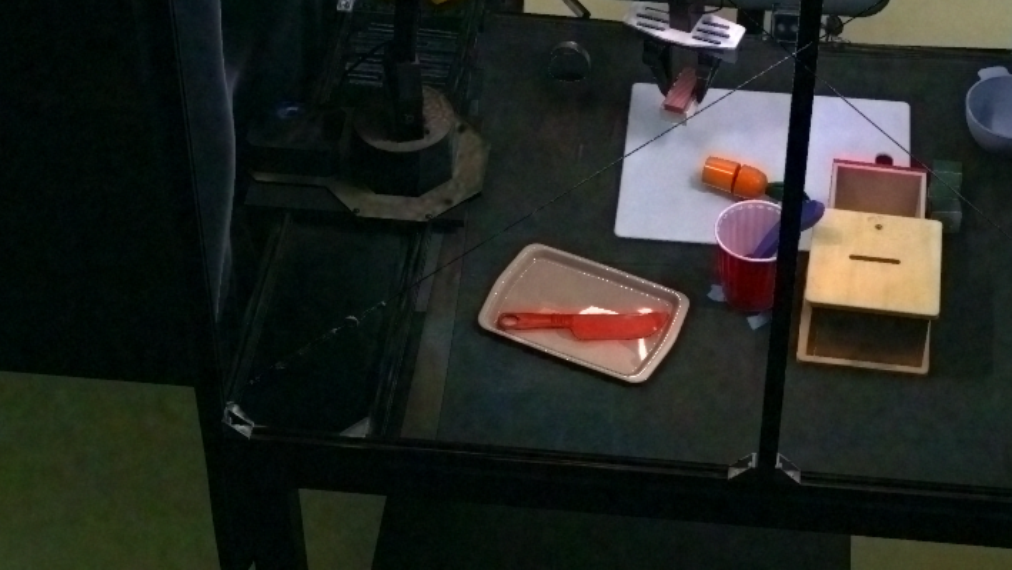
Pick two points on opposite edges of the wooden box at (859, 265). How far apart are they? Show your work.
Actual size ≈ 15.1 cm
Opposite edges: (809, 260), (940, 275)
Size in the image = √((940 − 809)² + (275 − 260)²) = 132 px
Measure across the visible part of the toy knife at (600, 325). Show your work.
Actual size ≈ 19.2 cm
Opposite edges: (499, 327), (663, 325)
Size in the image = √((663 − 499)² + (327 − 325)²) = 164 px
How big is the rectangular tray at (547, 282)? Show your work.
Actual size ≈ 22.9 cm
Opposite edges: (496, 280), (673, 344)
Size in the image = √((673 − 496)² + (344 − 280)²) = 188 px
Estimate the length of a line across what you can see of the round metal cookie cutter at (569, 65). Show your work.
Actual size ≈ 8.2 cm
Opposite edges: (569, 41), (569, 101)
Size in the image = 101 − 41 = 60 px
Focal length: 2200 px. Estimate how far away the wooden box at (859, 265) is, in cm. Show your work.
Depth = focal length × actual size ÷ size in the image = 2200 × 15.1 ÷ 132 = 251.7 cm
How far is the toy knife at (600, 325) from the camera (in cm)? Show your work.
Depth = focal length × actual size ÷ size in the image = 2200 × 19.2 ÷ 164 = 257.6 cm
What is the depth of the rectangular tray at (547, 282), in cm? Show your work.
Depth = focal length × actual size ÷ size in the image = 2200 × 22.9 ÷ 188 = 268.0 cm
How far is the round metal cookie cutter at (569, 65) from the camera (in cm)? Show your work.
Depth = focal length × actual size ÷ size in the image = 2200 × 8.2 ÷ 60 = 300.7 cm
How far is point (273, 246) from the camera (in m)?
2.649
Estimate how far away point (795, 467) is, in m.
2.405
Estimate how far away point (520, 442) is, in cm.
245.5
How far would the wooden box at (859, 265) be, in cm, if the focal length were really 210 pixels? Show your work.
Depth = focal length × actual size ÷ size in the image = 210 × 15.1 ÷ 132 = 24.0 cm
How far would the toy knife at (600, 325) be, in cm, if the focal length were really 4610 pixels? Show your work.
Depth = focal length × actual size ÷ size in the image = 4610 × 19.2 ÷ 164 = 539.7 cm
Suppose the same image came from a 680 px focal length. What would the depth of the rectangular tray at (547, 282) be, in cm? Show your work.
Depth = focal length × actual size ÷ size in the image = 680 × 22.9 ÷ 188 = 82.8 cm
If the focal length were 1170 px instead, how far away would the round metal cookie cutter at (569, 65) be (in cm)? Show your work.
Depth = focal length × actual size ÷ size in the image = 1170 × 8.2 ÷ 60 = 159.9 cm
